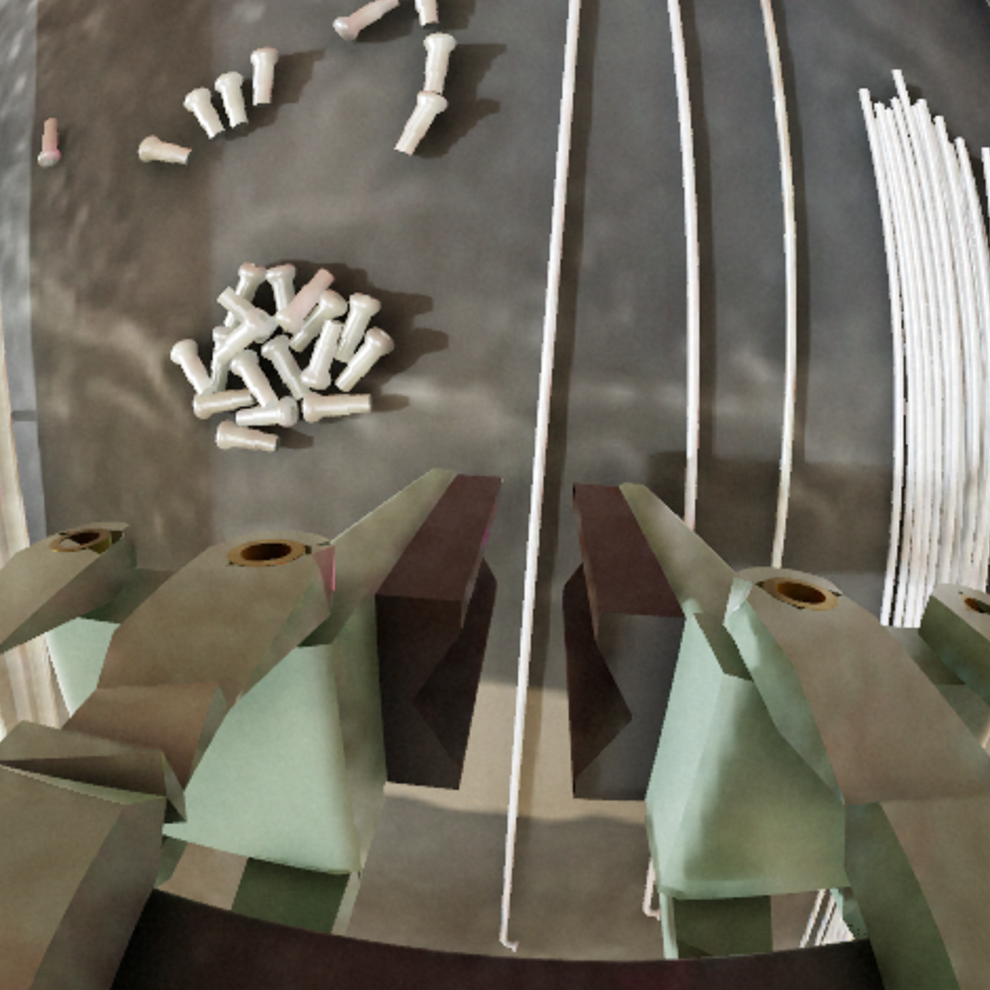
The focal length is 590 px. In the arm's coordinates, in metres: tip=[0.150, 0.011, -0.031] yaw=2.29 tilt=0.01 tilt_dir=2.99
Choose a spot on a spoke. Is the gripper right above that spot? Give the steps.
Spoke: at (550, 323)
Going straight down, the gripper lands at: (534, 512)
Error right in the picture ≈ 0.000 m
Error up in the picture ≈ 0.037 m
Picture right, in the arm's axes = (cos(yaw), sin(yaw)) = (cos(2.29), sin(2.29)) = (-0.659, 0.752)
Picture up, in the arm's axes = (-sin(yaw), cos(yaw)) = (-0.752, -0.659)
Move = error right · picture right + error up · picture up = 0.000 · (-0.659, 0.752) + 0.037 · (-0.752, -0.659) = (-0.028, -0.024) m
New position = tip + move = (0.150, 0.011) + (-0.028, -0.024) = (0.122, -0.013) m
Length of the move = √((-0.028)² + (-0.024)²) = 0.037 m
Lined up (within 0.02 m)? 0.037 ≥ 0.02, so no
